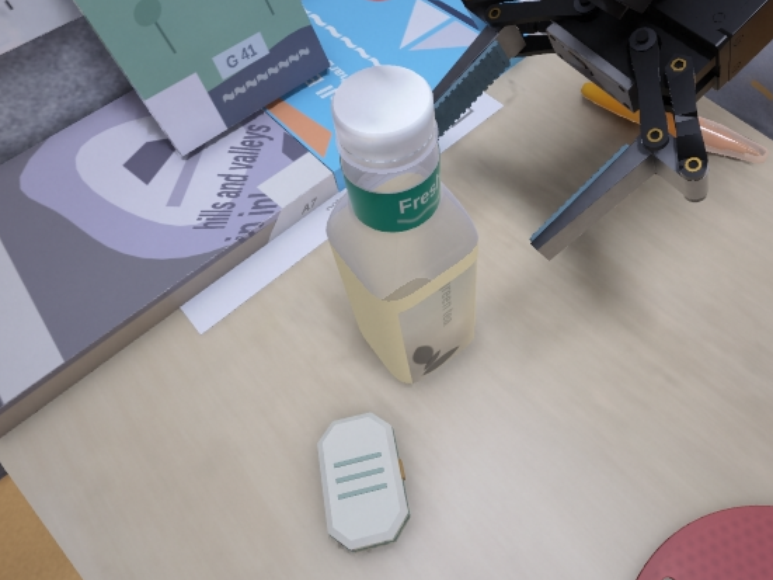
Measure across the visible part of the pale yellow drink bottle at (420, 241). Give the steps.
True span ≈ 6.9 cm
Edges: (339, 271), (473, 223)
Span in the image = √((473 - 339)² + (271 - 223)²) = 142 px
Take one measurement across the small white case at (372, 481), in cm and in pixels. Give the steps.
True span ≈ 4.4 cm
Edges: (322, 488), (405, 477)
Span in the image = √((405 - 322)² + (488 - 477)²) = 84 px
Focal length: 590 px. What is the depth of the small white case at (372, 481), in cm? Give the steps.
Depth = focal length × true span / span in the image = 590 × 4.4 / 84 = 30.9 cm
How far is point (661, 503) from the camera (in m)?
0.315
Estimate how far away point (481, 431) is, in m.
0.341
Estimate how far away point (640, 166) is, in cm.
25.4
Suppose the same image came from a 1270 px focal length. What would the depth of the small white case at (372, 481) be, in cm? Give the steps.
Depth = focal length × true span / span in the image = 1270 × 4.4 / 84 = 66.5 cm
